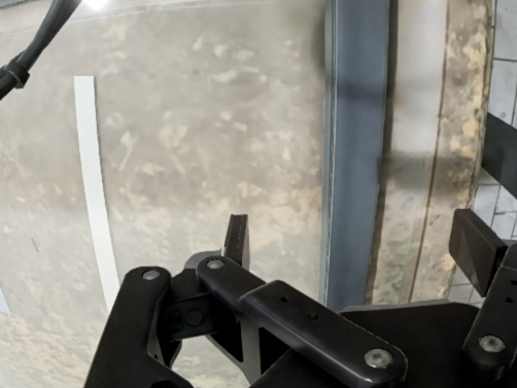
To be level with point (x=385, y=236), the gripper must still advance 5.7 inches.
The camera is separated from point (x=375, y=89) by 10.4 inches.
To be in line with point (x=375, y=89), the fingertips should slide 1.5 inches to the right.
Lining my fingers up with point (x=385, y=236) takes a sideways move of 2.5 inches to the right.
